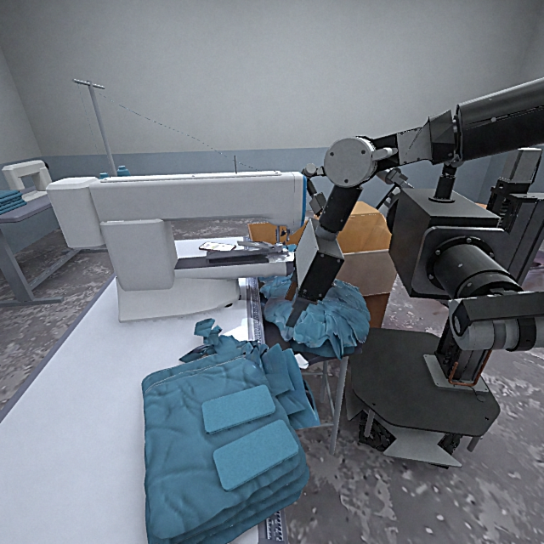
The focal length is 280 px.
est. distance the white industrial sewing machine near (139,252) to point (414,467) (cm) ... 132.5
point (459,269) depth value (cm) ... 62.8
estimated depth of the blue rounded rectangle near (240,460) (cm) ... 40.3
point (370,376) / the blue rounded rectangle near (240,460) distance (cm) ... 89.3
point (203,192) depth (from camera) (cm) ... 72.3
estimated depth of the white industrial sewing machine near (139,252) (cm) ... 76.7
